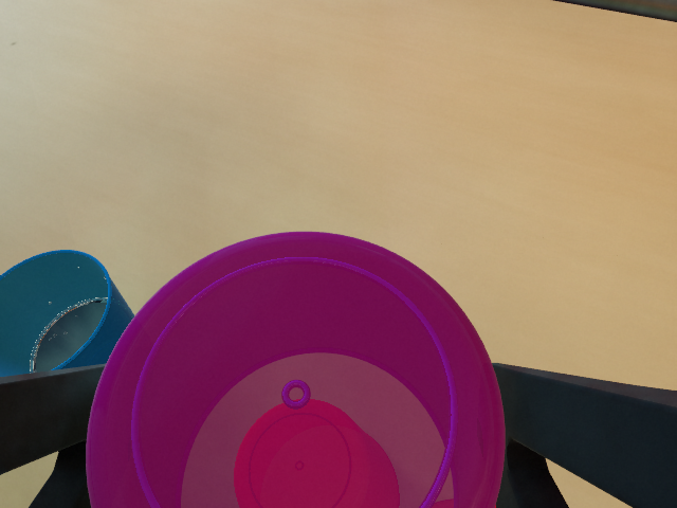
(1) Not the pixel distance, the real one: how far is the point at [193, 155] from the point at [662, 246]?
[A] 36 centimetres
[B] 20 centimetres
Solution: A
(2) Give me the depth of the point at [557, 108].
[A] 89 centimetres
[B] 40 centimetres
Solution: B
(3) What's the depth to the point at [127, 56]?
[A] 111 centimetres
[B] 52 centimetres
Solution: B
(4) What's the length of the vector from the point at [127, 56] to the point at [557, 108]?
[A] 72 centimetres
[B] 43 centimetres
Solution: B
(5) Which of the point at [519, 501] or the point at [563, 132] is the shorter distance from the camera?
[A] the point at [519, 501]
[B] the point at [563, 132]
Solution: A
